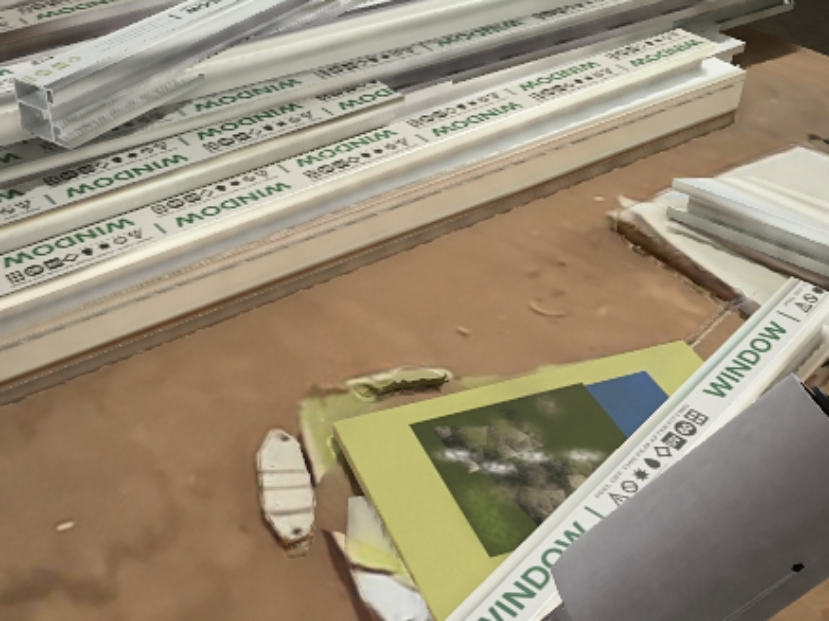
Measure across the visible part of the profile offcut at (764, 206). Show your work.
True size ~ 6.3 cm
Endpoints: (749, 247), (773, 183)
Size in pixels = sqrt((773 - 749)**2 + (247 - 183)**2) = 68 px
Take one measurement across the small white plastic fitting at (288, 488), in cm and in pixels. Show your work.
True size ~ 3.4 cm
Endpoints: (263, 492), (312, 485)
Size in pixels = sqrt((312 - 263)**2 + (492 - 485)**2) = 49 px
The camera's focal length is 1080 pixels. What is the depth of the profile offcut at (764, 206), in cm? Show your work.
Distance from the camera = focal length * true size / size in pixels = 1080 * 6.3 / 68 = 100.1 cm
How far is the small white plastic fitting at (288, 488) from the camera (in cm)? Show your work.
Distance from the camera = focal length * true size / size in pixels = 1080 * 3.4 / 49 = 74.9 cm
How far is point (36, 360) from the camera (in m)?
0.82
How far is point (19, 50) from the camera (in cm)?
106.1
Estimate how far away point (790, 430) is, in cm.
30.3
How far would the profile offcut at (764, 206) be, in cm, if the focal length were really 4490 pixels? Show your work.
Distance from the camera = focal length * true size / size in pixels = 4490 * 6.3 / 68 = 416.0 cm
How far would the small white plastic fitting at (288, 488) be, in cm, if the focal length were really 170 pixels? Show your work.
Distance from the camera = focal length * true size / size in pixels = 170 * 3.4 / 49 = 11.8 cm
